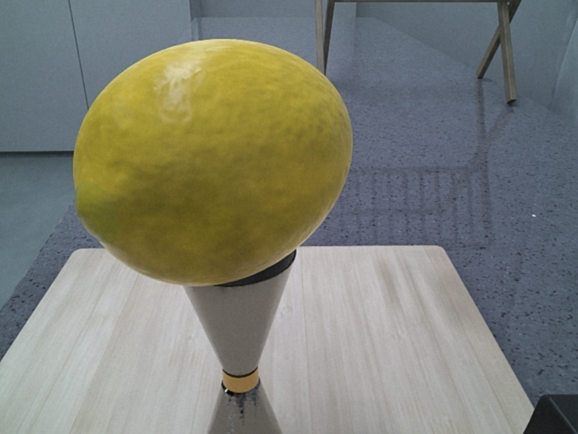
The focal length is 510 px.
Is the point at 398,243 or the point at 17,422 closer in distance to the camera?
the point at 17,422

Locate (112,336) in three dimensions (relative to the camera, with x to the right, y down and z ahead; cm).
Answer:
(-10.2, 6.9, 29.6)

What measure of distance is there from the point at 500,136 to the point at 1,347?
0.611 meters

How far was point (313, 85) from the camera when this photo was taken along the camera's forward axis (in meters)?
0.135

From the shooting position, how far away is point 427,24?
1.749 m

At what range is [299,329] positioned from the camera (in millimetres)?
302

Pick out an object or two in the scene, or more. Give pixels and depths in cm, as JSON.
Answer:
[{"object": "yellow lemon", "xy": [173, 206], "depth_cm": 11.0}]

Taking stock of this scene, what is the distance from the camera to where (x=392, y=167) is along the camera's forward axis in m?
0.577

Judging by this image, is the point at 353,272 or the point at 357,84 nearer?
the point at 353,272

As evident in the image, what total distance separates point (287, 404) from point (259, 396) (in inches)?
2.89

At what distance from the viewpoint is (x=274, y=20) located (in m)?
1.754

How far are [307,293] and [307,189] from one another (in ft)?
0.705

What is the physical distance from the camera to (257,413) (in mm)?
184

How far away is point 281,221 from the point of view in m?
0.123

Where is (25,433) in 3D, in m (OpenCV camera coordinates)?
(-0.121, 0.099, 0.236)

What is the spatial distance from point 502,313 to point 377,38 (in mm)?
1203

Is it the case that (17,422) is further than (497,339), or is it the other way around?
(497,339)

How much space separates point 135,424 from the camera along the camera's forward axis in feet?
0.790
